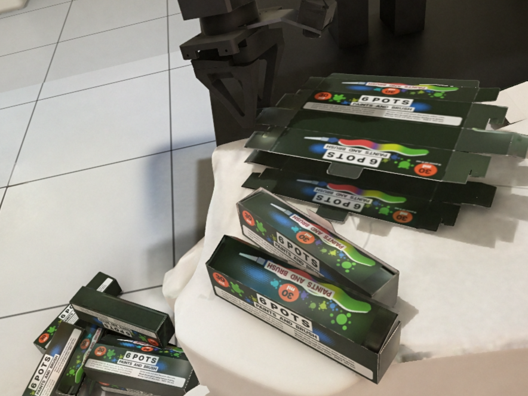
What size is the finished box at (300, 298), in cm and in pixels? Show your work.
Actual size ≈ 16.5 cm
Edges: (213, 251), (397, 352)
Apparent size = √((397 - 213)² + (352 - 251)²) = 210 px
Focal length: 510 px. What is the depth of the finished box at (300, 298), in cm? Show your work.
Distance from the camera = focal length · actual size / apparent size = 510 · 16.5 / 210 = 40.1 cm
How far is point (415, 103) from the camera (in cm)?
49.6
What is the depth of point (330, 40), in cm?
89.6
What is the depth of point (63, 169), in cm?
121.4
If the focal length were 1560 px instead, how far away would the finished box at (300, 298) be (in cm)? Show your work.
Distance from the camera = focal length · actual size / apparent size = 1560 · 16.5 / 210 = 122.6 cm
